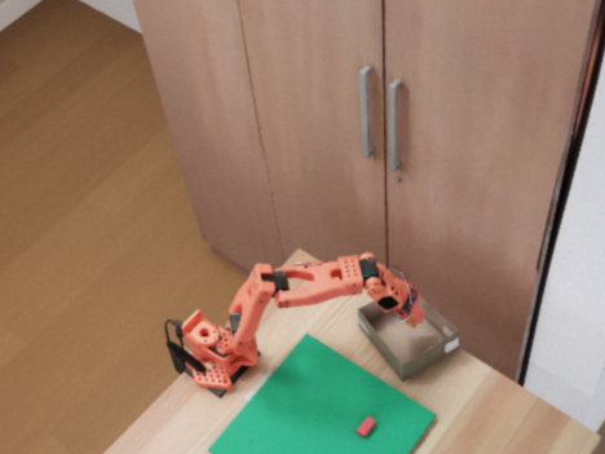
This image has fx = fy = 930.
Is it more than 1m from the camera to the cupboard @ [204, 69]? Write 1 for yes and 0 for no. -> 1
Tell me the distance from the viewpoint to the green board @ [282, 436]. Measure in m. Tell me briefly. -> Around 1.44m.
What is the direct line distance between the cupboard @ [204, 69] and the green board @ [282, 436] in m? Tell me briefly. -> That's roughly 0.79m.
